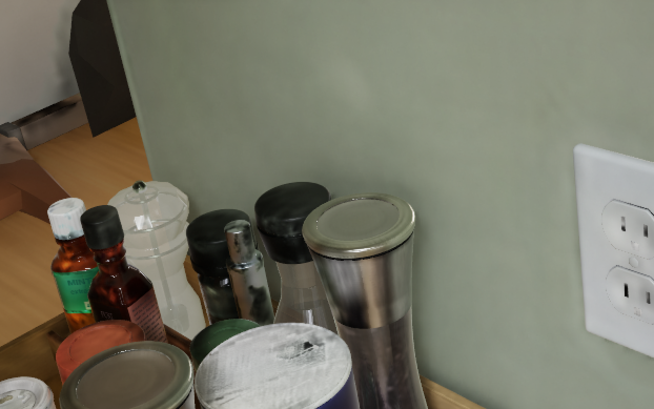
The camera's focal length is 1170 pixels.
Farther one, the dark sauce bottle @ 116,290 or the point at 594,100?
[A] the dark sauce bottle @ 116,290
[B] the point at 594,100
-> [A]
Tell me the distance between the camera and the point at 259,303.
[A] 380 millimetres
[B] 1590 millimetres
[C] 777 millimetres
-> [C]
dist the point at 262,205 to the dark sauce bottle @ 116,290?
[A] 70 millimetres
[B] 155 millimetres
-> [B]
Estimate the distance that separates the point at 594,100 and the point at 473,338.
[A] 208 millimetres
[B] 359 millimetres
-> [A]
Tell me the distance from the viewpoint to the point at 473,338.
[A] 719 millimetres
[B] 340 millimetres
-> [A]
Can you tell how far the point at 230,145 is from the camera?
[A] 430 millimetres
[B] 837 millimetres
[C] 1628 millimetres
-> [B]
